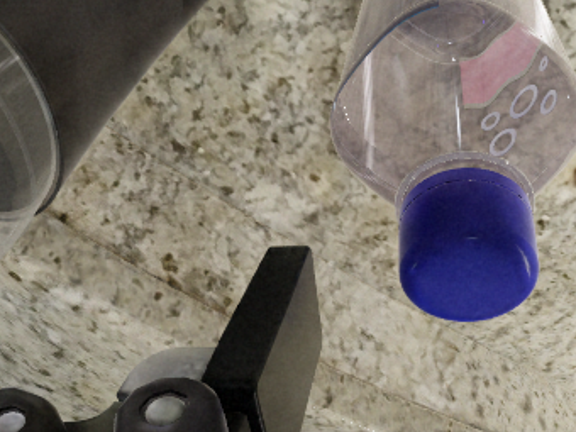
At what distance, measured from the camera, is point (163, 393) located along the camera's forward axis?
5.8cm

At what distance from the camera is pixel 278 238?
366 millimetres

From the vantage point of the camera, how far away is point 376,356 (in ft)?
1.162

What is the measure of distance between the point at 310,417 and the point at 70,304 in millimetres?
142

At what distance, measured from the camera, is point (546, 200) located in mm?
308

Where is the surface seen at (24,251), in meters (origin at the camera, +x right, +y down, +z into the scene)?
(-0.129, 0.018, 0.253)

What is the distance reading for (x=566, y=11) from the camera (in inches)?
8.95

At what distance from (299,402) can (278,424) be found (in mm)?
12

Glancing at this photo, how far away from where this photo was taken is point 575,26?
23.1 cm

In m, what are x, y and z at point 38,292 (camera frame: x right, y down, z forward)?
(-0.127, 0.038, 0.263)

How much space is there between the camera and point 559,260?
33.9 centimetres

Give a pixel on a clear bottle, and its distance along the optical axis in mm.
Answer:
(514, 88), 118 mm

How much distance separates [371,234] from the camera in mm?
354

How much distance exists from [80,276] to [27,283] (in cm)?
2.8
